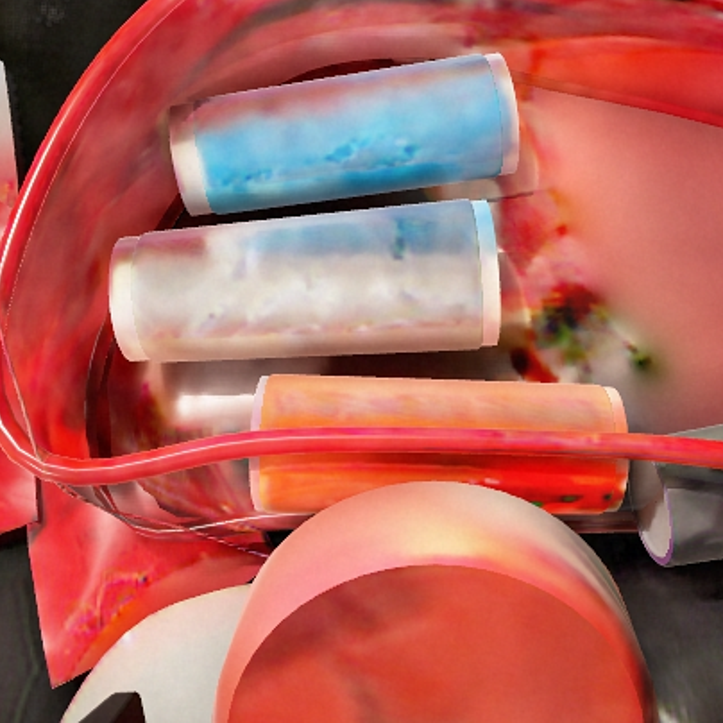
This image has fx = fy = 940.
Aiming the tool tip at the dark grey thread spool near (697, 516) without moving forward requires 3.5cm to the right and 1.0cm up.
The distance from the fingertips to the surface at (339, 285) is 5.6cm.
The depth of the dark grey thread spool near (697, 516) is 12.5cm.
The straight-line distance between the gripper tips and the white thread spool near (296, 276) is 5.9cm.
